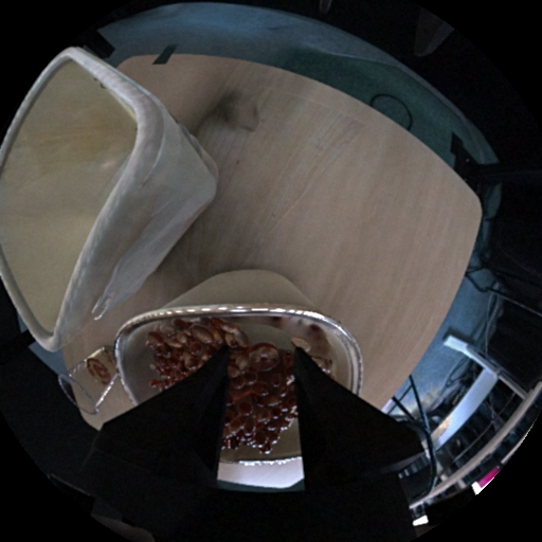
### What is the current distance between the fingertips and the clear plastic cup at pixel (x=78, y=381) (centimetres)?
Estimated at 23.7cm.

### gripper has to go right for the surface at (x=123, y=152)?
No

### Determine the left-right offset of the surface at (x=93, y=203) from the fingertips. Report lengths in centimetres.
20.6cm to the left, roughly.

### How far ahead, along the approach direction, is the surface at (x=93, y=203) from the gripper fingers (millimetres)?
117mm more.

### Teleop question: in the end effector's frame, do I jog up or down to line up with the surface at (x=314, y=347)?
It's down in the gripper's frame.

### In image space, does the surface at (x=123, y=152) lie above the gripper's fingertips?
Yes.

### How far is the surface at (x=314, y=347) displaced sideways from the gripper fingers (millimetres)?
About 34mm to the right, I think.

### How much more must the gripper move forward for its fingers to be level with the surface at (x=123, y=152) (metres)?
Approx. 0.125m.

